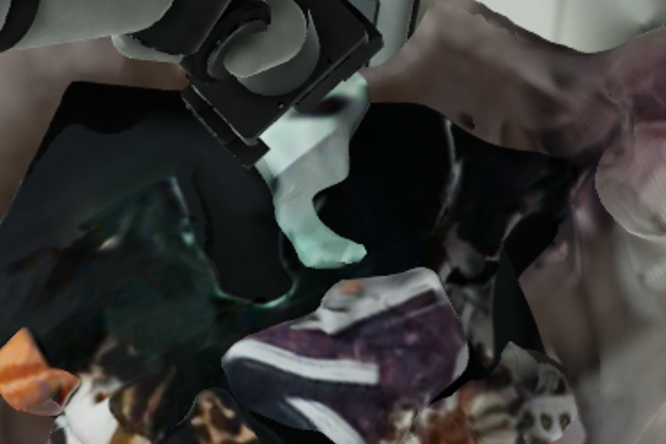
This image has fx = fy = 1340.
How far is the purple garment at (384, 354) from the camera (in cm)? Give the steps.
True size ≈ 17.5 cm
Opposite edges: (274, 420), (455, 313)
Apparent size = √((455 − 274)² + (420 − 313)²) = 210 px
Depth = focal length × true size ÷ apparent size = 1340 × 17.5 ÷ 210 = 111.7 cm
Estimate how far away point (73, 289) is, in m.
1.10
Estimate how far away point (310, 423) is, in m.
1.07
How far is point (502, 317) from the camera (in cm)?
114.8
